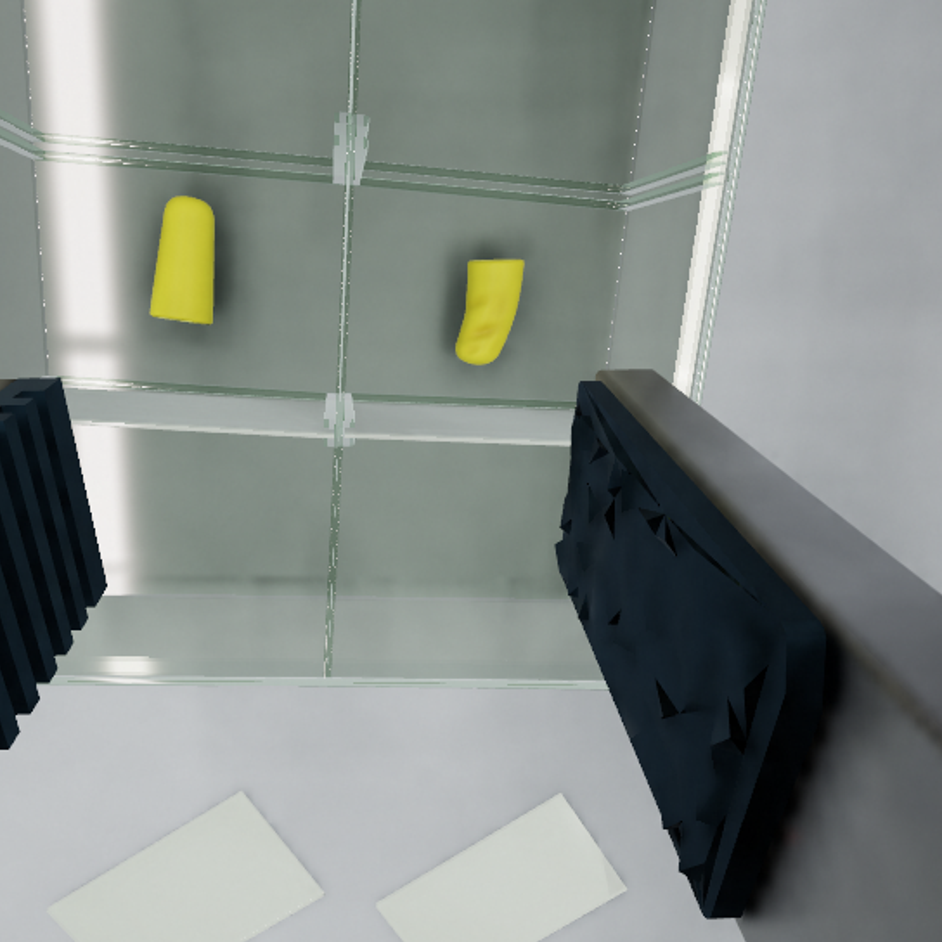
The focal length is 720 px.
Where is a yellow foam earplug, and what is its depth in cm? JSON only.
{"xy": [191, 286], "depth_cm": 14.5}
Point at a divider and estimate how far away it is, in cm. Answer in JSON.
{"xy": [511, 421], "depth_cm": 14.9}
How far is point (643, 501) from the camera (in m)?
0.054
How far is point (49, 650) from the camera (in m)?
0.066
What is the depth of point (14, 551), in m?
0.061
